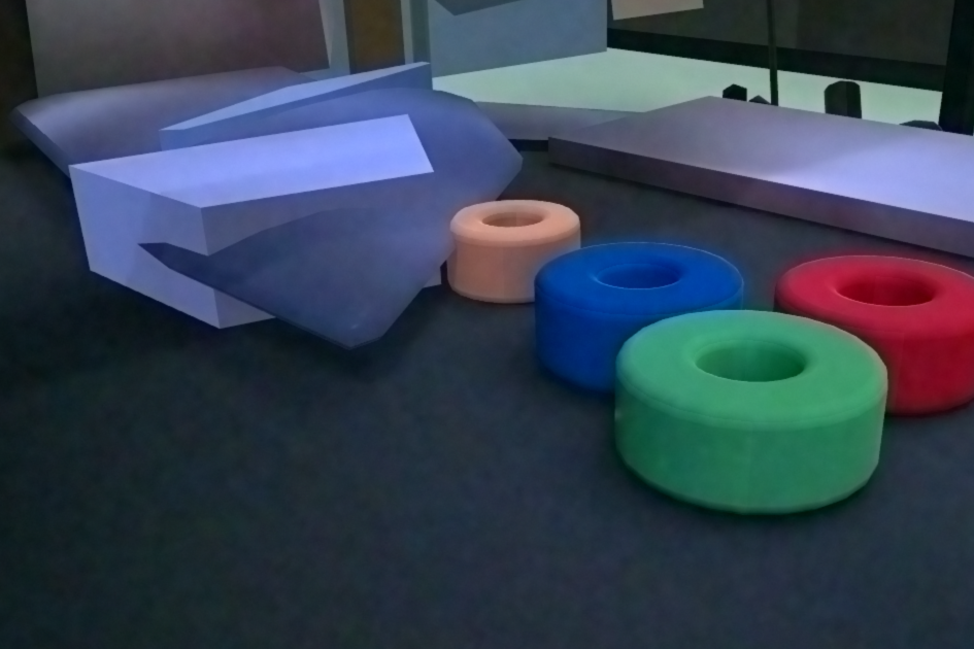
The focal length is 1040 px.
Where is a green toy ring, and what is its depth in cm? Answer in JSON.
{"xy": [808, 430], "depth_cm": 13.2}
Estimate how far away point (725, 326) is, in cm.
15.7
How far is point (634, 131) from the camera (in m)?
0.321
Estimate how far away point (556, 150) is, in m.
0.318
